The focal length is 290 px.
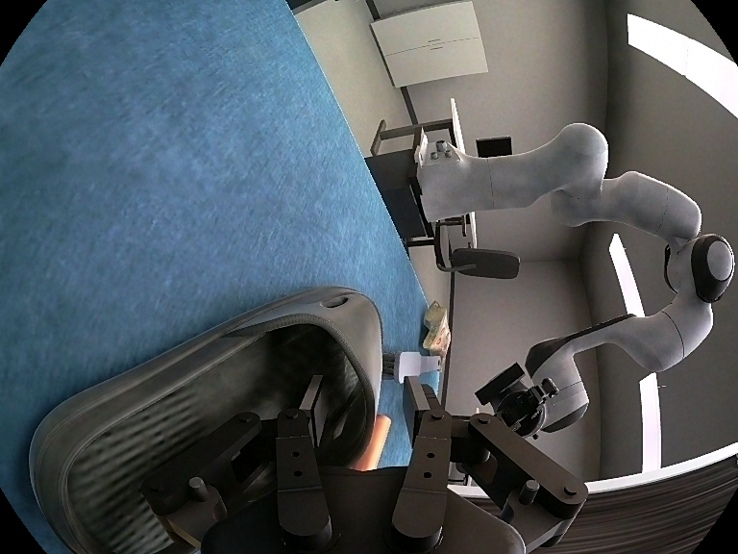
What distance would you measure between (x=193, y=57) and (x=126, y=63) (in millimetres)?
44

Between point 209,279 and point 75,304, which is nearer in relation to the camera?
point 75,304

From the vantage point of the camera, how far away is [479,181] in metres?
0.51

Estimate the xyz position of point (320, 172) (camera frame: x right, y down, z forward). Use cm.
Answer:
(-4.1, -8.8, 23.6)

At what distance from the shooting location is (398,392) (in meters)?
0.40

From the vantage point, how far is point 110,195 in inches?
3.22

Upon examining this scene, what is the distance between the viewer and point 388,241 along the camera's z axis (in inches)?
15.29

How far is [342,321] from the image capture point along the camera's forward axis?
15.1cm

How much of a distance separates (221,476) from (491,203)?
577 millimetres

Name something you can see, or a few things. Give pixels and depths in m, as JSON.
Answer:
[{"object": "gold packet", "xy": [434, 318], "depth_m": 0.525}]

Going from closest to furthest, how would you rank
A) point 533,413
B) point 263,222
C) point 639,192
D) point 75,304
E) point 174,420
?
point 75,304 → point 174,420 → point 263,222 → point 533,413 → point 639,192

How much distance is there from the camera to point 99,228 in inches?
3.09

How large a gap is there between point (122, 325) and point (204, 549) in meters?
0.09

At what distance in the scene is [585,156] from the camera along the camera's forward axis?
14.72 inches

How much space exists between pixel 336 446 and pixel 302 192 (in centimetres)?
17.7

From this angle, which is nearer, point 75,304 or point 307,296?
point 75,304

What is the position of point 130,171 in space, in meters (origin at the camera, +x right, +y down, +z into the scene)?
(-0.101, -0.045, 0.090)

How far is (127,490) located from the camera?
0.06m
